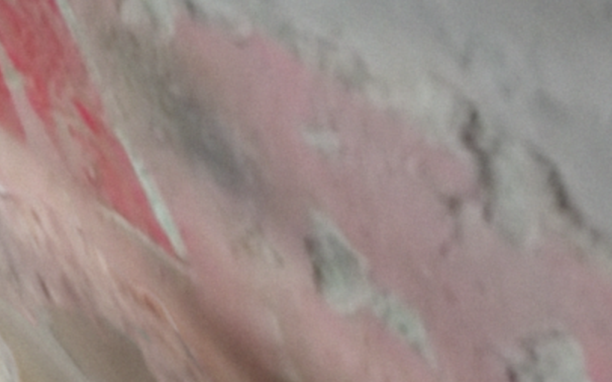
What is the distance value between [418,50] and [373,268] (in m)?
0.07

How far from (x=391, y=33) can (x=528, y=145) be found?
1.39 inches

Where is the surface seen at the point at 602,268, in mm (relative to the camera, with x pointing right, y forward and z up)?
(58, 227, -15)

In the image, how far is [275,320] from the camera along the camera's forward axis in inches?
13.20

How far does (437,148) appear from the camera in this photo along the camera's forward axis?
0.779ft

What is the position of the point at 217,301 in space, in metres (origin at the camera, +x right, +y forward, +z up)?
(-0.027, 0.353, -0.033)

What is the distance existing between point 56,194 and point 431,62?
200mm

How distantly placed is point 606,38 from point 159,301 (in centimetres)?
22.2

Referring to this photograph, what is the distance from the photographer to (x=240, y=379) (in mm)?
370

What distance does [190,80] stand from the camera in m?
0.29

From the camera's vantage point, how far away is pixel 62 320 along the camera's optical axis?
47.7 cm

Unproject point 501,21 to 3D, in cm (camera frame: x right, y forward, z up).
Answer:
(3.6, 21.1, 3.1)

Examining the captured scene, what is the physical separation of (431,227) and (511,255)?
0.80 inches

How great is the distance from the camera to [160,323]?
39.8 cm

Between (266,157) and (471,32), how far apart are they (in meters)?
0.08

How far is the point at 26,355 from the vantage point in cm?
54.9

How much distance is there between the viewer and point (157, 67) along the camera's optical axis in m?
0.29

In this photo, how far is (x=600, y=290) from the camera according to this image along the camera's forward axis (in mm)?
231
